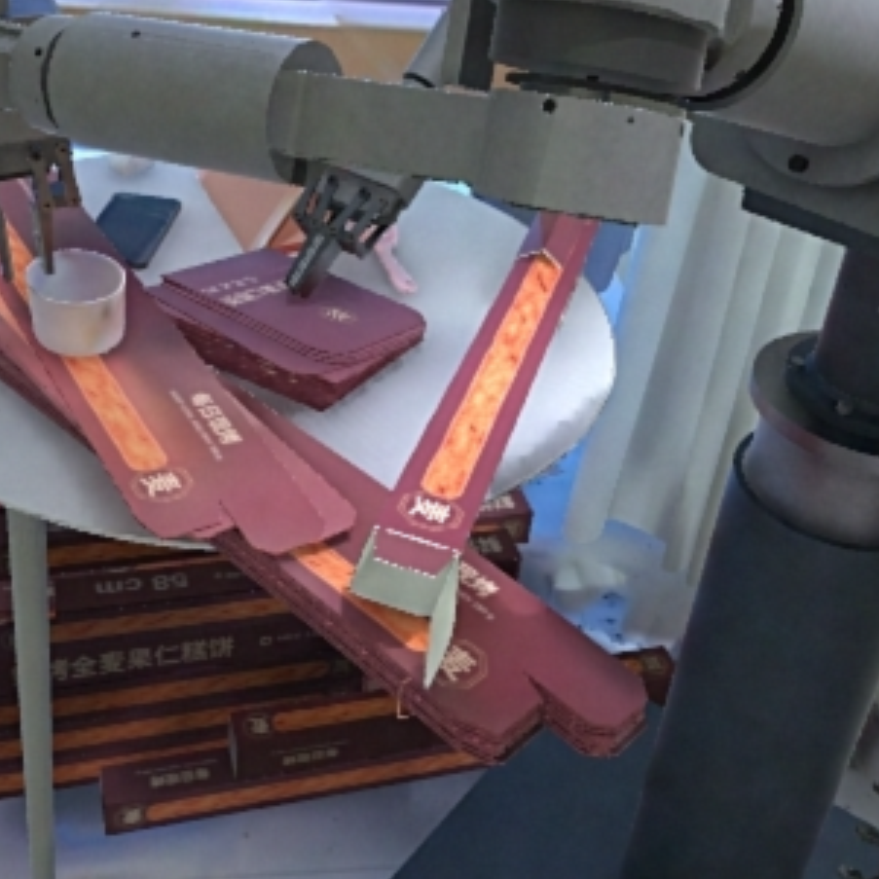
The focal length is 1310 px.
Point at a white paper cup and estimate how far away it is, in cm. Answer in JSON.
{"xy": [77, 296], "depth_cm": 110.2}
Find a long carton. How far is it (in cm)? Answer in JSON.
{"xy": [235, 678], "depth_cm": 160.9}
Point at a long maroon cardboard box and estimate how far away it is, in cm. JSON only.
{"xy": [471, 424], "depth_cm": 94.8}
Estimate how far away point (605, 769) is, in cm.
142.5
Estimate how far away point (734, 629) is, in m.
0.971
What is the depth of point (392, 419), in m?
1.086
